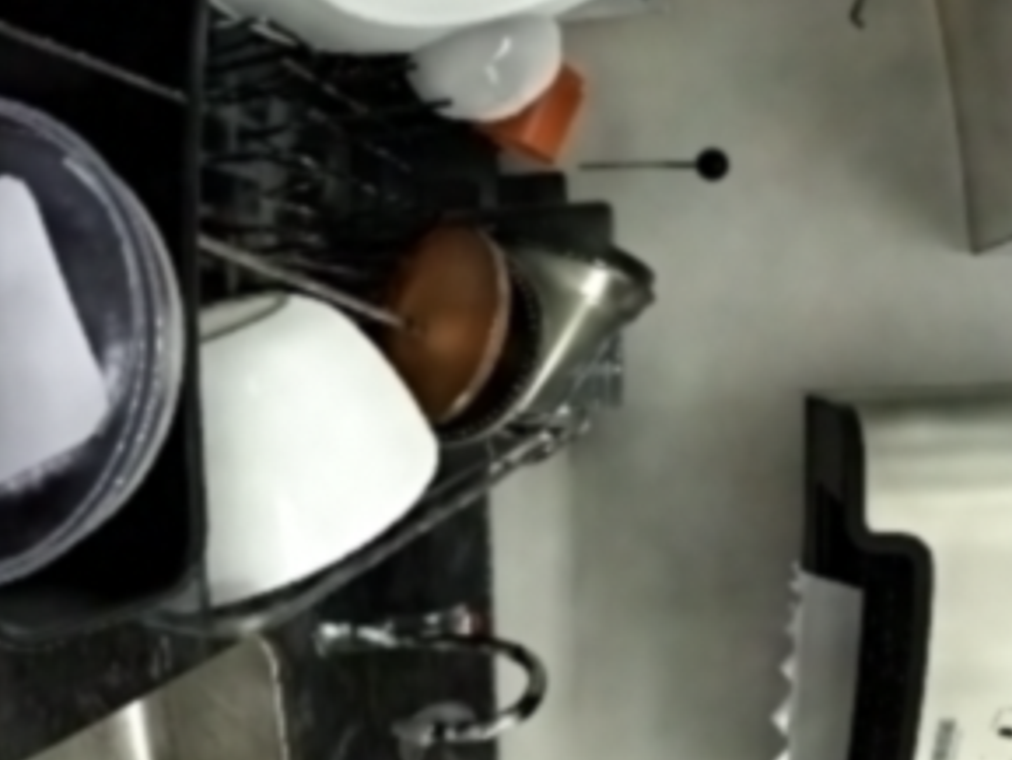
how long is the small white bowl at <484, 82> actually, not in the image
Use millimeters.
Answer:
68 millimetres.
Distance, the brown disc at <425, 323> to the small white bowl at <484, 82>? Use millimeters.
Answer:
111 millimetres.
